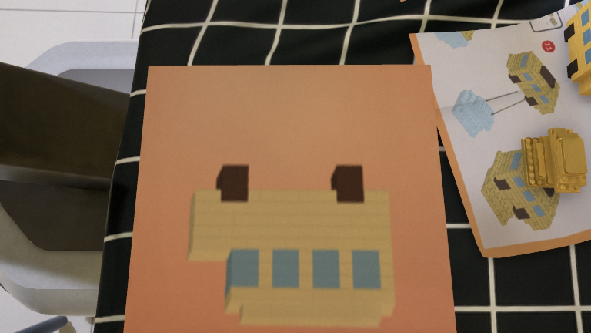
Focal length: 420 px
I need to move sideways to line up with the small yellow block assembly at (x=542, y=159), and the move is 134 mm right.
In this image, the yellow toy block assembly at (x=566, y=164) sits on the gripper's right.
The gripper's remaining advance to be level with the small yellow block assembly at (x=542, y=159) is 97 mm.
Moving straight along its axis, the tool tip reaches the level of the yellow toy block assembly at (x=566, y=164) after 87 mm.
